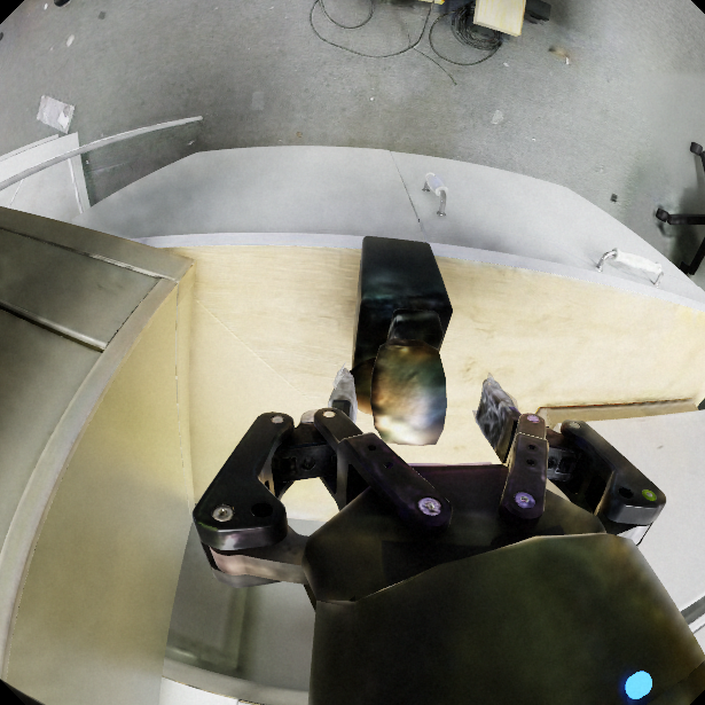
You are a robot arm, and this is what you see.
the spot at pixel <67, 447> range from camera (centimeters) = 12.4
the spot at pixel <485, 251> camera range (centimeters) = 28.0
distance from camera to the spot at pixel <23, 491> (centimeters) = 9.9
